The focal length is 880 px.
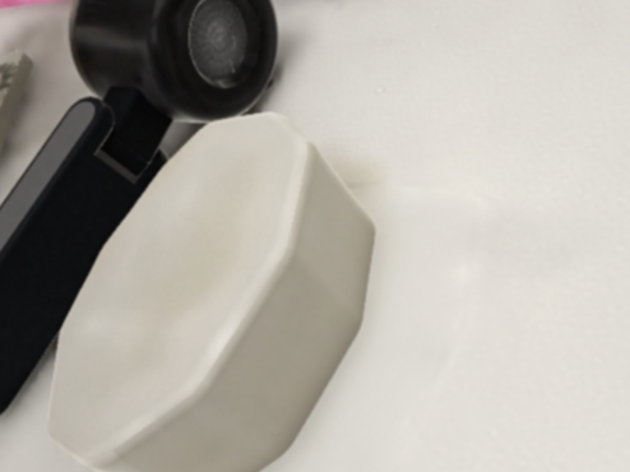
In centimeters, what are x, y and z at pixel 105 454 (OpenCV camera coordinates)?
(-4.9, 5.1, 20.6)

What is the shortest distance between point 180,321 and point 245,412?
1.07 inches

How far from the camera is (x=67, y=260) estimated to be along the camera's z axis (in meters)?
0.296

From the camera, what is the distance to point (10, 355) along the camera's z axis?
0.958 feet

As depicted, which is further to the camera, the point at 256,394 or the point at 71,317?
the point at 71,317

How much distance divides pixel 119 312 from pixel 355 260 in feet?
0.212

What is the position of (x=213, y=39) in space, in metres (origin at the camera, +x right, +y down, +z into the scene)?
(-0.035, -0.067, 0.301)

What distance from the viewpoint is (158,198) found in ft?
0.834

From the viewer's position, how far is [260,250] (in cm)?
21.6

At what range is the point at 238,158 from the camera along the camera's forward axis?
0.242 m

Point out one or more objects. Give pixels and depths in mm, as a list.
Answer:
- black handheld fan (148, 71): 288 mm

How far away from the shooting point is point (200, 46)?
0.977 feet

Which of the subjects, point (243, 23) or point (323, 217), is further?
point (243, 23)

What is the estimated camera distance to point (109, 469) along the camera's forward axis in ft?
0.689

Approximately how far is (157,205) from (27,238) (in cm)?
5.6

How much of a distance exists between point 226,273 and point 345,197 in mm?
43

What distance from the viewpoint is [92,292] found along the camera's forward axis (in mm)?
246

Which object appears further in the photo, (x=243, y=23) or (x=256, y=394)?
(x=243, y=23)
